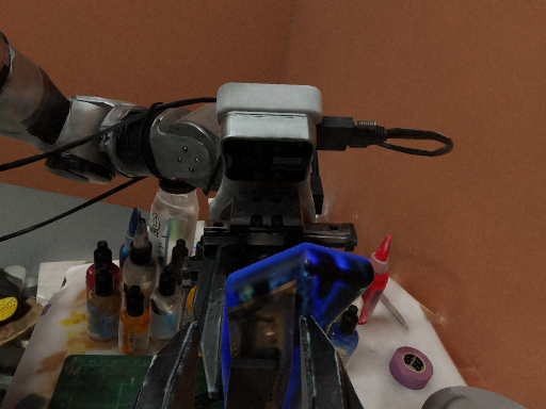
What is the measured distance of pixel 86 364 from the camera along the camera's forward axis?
15.40 inches

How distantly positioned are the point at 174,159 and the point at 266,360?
0.212 metres

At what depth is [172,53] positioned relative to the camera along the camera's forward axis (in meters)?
1.540

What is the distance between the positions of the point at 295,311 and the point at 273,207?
0.296ft

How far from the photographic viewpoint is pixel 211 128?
0.293 meters

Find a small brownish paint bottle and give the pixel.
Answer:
(100, 332)

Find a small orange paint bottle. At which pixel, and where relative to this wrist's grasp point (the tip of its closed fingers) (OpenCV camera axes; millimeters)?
(131, 333), offset (-128, 90, 272)

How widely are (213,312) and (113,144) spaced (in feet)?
0.740

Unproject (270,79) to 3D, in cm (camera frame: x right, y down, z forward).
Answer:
(-1.0, -47.8, 156.7)

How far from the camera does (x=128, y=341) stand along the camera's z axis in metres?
0.398

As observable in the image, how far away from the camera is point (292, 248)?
122mm

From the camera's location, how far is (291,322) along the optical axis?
12.5cm

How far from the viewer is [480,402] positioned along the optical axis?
0.383m

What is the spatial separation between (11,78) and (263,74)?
1.349m

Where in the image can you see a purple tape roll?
[401, 374]

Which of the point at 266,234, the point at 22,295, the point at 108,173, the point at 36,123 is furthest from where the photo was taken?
the point at 22,295

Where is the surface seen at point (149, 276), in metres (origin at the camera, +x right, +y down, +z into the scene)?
(-0.122, 0.071, 0.408)

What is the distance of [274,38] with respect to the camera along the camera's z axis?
1.493m

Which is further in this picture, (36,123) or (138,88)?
(138,88)

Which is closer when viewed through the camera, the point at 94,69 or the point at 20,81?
the point at 20,81
